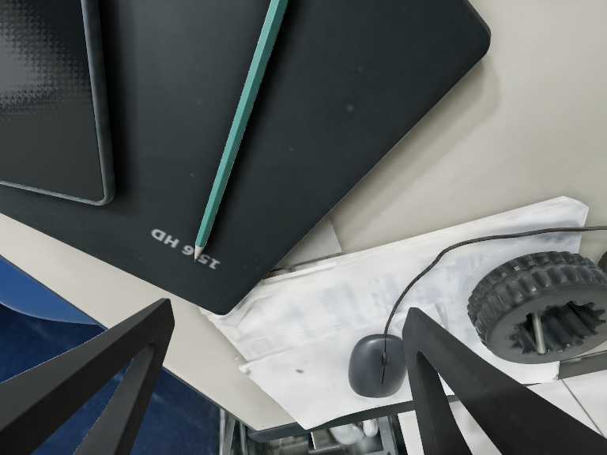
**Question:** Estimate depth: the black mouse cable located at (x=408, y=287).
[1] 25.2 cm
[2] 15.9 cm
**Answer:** [1] 25.2 cm

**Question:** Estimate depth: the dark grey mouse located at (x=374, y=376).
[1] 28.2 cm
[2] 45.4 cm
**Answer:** [1] 28.2 cm

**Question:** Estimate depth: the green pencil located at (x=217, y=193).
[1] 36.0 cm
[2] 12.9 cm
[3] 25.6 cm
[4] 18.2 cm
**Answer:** [4] 18.2 cm

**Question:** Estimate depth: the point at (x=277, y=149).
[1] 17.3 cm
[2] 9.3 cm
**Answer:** [1] 17.3 cm

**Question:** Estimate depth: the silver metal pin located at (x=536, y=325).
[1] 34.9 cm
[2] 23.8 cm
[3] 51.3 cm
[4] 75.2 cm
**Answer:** [2] 23.8 cm

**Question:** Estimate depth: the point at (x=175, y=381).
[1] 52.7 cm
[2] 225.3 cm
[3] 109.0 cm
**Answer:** [3] 109.0 cm

